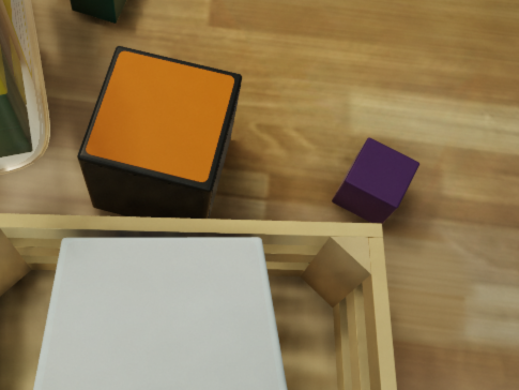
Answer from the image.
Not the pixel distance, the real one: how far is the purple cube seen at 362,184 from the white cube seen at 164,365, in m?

0.137 meters

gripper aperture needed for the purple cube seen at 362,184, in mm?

It measures about 26 millimeters.

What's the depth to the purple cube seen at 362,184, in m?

Estimated at 0.272 meters.

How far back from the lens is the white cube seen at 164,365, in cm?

The white cube seen at 164,365 sits about 17.9 centimeters away.

